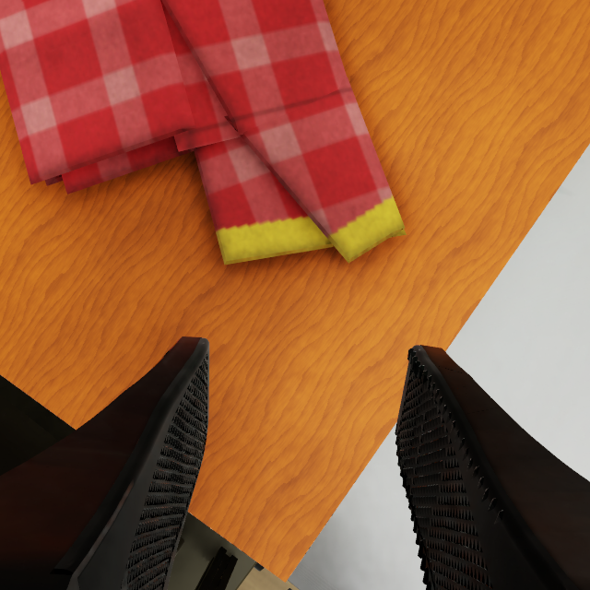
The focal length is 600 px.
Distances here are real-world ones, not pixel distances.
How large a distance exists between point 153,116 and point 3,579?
0.760 ft

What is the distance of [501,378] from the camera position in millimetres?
352

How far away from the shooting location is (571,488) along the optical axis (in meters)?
0.072

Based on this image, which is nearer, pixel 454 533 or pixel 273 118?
pixel 454 533

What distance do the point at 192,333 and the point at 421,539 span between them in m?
0.183

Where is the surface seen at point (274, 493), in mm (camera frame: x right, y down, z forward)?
(-9, 88, 268)

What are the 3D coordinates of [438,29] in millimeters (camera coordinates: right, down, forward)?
(63, -117, 270)

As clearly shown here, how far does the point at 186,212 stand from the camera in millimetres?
275

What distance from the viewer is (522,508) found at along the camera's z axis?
0.221 ft

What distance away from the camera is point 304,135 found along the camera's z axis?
0.852 ft

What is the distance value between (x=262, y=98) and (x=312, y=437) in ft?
0.488

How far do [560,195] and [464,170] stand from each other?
0.389ft

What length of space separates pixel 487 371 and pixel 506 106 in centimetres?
15.6

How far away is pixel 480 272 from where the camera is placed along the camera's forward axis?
0.264 meters

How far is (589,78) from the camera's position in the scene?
0.866 feet

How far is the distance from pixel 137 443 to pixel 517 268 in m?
0.316

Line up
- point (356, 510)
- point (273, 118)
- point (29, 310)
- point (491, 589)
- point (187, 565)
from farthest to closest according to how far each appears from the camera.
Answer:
point (187, 565) → point (356, 510) → point (29, 310) → point (273, 118) → point (491, 589)

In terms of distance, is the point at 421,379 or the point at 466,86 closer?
the point at 421,379

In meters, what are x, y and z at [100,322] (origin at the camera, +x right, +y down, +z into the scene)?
(-0.089, 0.012, 0.276)

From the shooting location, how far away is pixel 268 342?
270 mm

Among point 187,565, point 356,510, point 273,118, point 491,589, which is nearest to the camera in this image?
point 491,589

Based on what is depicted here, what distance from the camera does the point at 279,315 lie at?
270mm

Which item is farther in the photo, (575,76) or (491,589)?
(575,76)
